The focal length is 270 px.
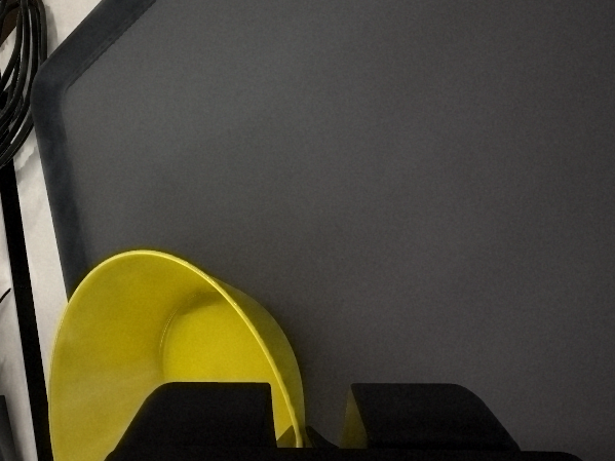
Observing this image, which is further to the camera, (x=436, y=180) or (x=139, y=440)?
(x=436, y=180)

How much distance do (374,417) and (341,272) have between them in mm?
141

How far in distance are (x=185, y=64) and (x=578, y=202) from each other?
0.285m

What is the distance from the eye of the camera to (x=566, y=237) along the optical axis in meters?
0.145

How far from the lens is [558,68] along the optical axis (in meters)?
0.148

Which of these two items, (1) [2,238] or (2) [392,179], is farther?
(1) [2,238]

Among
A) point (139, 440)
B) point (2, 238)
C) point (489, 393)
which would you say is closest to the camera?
point (139, 440)

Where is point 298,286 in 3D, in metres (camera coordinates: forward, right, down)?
(0.190, -0.008, 0.039)

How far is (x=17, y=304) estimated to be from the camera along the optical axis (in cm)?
30.2

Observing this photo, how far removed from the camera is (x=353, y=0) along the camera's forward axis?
0.183m

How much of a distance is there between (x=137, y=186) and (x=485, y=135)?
274mm

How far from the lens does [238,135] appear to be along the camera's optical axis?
0.210 m

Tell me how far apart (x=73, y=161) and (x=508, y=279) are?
1.321 feet

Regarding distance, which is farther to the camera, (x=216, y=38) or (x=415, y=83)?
(x=216, y=38)

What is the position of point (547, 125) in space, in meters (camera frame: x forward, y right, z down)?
(0.149, 0.119, -0.052)

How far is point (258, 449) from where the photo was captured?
0.109ft

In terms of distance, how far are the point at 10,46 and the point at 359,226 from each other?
0.545 meters

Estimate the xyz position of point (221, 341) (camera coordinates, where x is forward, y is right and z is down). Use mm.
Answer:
(185, -61, 77)

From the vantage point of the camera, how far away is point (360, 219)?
0.177 m

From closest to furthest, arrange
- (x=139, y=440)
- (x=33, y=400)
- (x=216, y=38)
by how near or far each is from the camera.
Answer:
(x=139, y=440) < (x=216, y=38) < (x=33, y=400)

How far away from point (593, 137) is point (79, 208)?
407 millimetres

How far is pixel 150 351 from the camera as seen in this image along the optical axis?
0.200 meters

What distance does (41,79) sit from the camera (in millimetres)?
275
